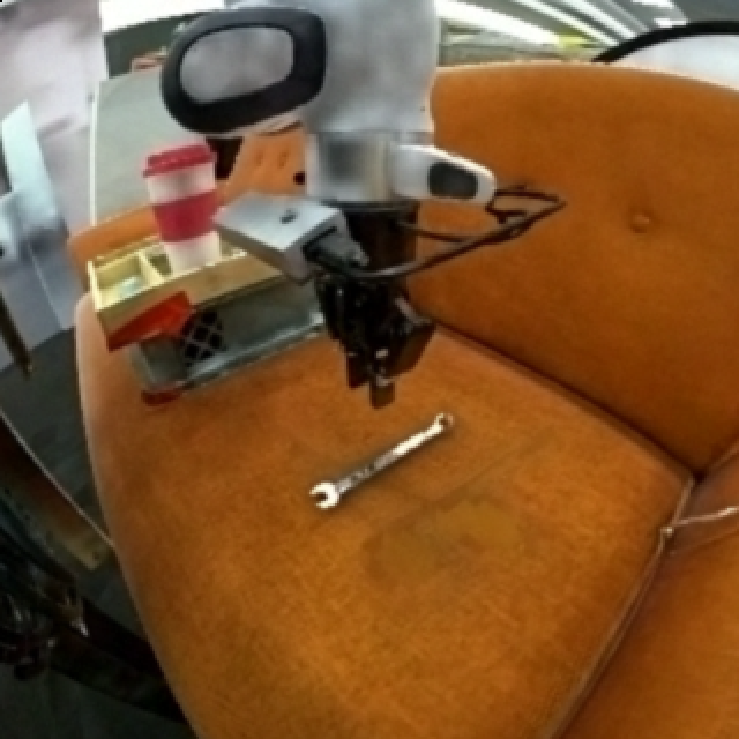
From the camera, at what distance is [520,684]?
209 millimetres

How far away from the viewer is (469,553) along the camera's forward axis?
0.992 ft

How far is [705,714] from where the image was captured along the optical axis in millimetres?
106

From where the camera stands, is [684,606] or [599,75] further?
[599,75]

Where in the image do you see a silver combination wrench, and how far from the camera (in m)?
(421, 437), 0.414 m

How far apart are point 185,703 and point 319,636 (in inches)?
5.85

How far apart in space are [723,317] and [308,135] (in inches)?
16.53

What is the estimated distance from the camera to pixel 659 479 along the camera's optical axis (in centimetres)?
35.4

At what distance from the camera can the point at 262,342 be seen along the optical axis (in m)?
0.57

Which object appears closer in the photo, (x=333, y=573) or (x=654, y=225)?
(x=333, y=573)

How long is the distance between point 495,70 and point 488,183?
516mm

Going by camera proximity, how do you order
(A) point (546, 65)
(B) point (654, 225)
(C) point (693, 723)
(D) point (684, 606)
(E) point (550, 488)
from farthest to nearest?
(A) point (546, 65)
(B) point (654, 225)
(E) point (550, 488)
(D) point (684, 606)
(C) point (693, 723)

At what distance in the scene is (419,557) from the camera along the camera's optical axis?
0.30 metres

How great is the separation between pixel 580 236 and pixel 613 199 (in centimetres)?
6.3

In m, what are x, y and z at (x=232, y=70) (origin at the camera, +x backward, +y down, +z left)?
(-0.194, -0.177, 0.082)

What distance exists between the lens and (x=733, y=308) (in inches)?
12.44

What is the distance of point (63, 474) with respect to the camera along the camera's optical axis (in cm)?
105.5

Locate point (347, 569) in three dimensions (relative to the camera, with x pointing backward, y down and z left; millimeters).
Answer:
(-299, 155, 20)
